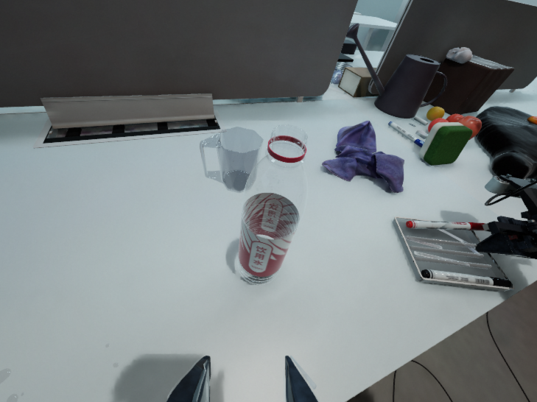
Q: Project the fingertip-to-marker tray at (x=434, y=255) vector onto the approach axis: how long is it? I need it in centimeters.
A: 28.5
Q: How deep is the point at (x=99, y=387) relative to the fingertips, in the gripper's pointing direction? I need it in centimeters.
A: 12.0
Q: Tell me if the tool tip is pointed at the water bottle at (x=262, y=225) with no more than 1 cm of miss.
A: no
Q: What left-right and up-down translation of the end effector aligns it with the clear grey mug at (x=233, y=156), leaving depth alone? I need it in centimeters.
A: 4.4 left / 9.7 up
Q: Which lies nearer to the arm's fingertips, the point at (x=173, y=308) or the point at (x=131, y=213)?
A: point at (x=173, y=308)
Q: how far sideways is the marker tray at (x=434, y=255) from the tool tip
I need it in centimeters.
A: 30.0 right
